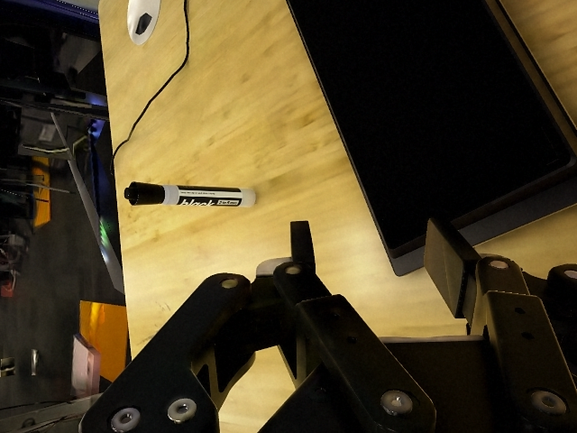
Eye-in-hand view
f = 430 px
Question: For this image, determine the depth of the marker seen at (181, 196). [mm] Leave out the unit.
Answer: 347

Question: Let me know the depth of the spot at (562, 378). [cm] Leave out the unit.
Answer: 7.7

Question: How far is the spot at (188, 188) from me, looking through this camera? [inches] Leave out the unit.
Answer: 13.9

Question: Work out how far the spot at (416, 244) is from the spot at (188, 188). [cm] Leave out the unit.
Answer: 18.7

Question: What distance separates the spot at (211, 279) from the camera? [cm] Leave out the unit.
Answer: 12.1

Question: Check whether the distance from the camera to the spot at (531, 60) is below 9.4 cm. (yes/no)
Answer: No.

